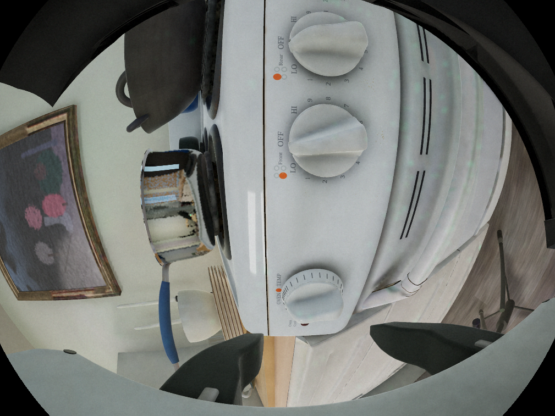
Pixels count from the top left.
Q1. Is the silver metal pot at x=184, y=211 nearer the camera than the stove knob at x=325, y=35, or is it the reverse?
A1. The stove knob is in front.

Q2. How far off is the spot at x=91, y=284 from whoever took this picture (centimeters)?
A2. 60.3 cm.

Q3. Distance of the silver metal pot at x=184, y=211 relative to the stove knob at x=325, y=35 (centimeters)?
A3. Roughly 20.6 cm.

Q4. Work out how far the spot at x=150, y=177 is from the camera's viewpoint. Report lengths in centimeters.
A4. The spot at x=150, y=177 sits about 20.5 cm away.

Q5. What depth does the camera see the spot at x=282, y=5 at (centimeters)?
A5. I'd estimate 10.0 cm.

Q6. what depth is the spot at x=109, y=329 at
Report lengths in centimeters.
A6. 71.1 cm, roughly.

